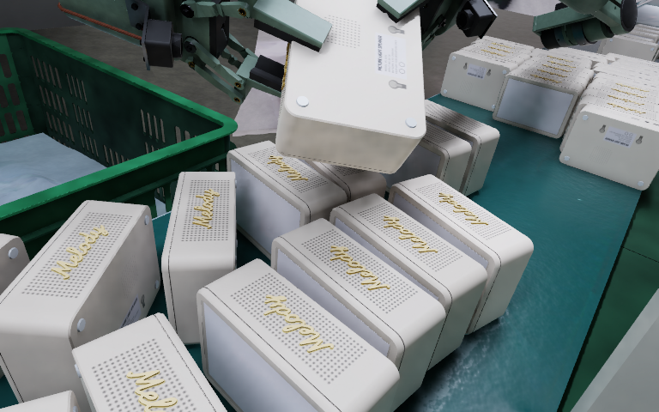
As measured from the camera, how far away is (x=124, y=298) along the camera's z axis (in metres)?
0.345

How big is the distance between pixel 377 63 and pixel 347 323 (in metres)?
0.190

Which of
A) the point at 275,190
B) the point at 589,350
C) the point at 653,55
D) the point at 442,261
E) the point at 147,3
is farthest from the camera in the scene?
the point at 653,55

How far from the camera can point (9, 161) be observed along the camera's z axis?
2.760 feet

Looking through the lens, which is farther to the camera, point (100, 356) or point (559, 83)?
point (559, 83)

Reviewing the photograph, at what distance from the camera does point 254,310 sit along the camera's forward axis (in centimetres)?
28.9

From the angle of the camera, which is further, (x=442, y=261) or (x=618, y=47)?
(x=618, y=47)

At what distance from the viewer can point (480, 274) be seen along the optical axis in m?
0.348

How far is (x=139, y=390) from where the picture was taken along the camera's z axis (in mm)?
233

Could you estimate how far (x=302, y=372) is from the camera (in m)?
0.254

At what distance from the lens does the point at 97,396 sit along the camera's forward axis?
22.9cm

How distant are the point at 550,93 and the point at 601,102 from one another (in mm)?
97

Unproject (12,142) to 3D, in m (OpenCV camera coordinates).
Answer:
(-0.671, -0.135, 0.925)

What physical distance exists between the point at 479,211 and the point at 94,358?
1.108ft

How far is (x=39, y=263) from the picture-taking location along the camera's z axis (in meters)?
0.304

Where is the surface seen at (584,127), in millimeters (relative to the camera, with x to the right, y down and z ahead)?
(427, -131, 732)

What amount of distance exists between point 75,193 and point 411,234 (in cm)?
33.7

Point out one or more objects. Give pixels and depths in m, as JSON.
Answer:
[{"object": "speaker", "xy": [294, 360], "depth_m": 0.260}, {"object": "green plastic crate", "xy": [105, 102], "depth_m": 0.773}, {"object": "translucent plastic bags", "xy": [35, 148], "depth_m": 0.910}]
